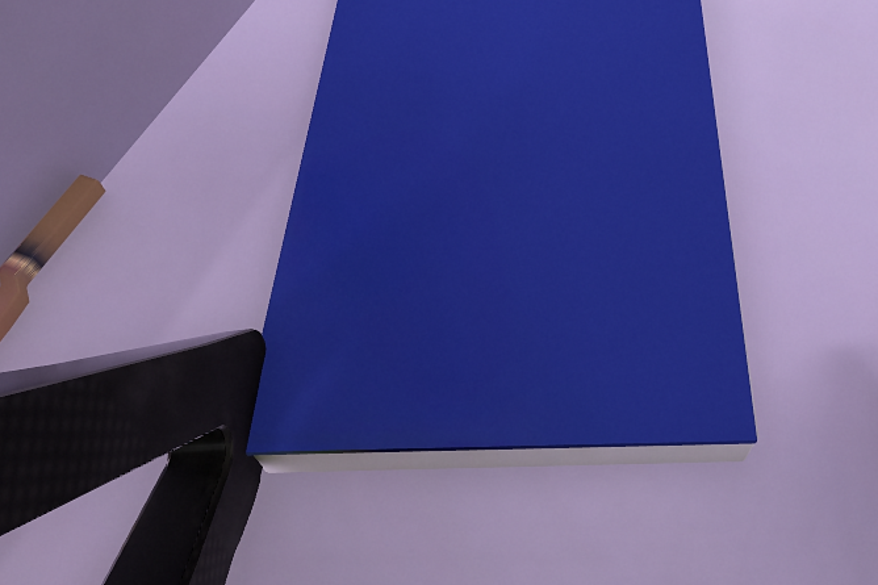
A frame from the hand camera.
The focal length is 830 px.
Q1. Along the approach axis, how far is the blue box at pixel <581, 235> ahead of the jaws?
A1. 1.5cm.

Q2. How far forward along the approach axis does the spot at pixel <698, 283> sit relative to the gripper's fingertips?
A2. 0.9cm.

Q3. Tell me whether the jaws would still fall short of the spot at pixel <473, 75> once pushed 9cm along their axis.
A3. No.

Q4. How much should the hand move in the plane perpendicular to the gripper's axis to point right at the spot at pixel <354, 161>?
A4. Left 3.3cm, up 2.0cm.

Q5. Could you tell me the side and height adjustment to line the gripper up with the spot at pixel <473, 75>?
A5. Left 1.6cm, up 2.9cm.

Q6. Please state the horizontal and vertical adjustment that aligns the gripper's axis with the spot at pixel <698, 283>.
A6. Right 1.6cm, up 0.8cm.

